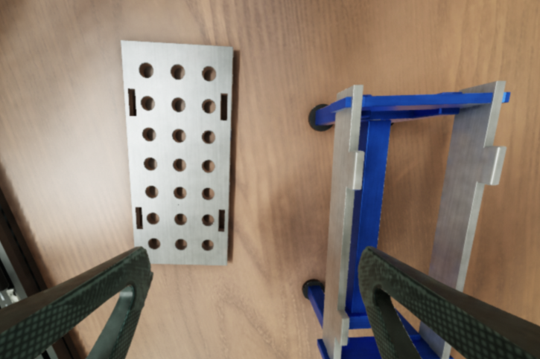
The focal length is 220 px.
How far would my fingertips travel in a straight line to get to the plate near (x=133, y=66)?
about 0.171 m
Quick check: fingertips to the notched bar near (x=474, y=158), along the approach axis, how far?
about 0.051 m
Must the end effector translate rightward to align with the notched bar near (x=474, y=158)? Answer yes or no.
yes
